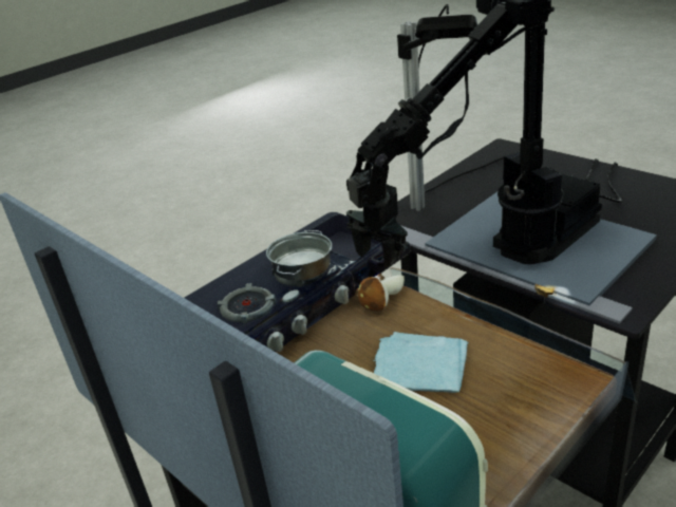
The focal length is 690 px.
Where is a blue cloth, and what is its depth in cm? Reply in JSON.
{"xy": [418, 353], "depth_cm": 95.4}
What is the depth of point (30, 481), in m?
1.74
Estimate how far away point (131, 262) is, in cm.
259.7
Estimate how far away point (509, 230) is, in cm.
110.2
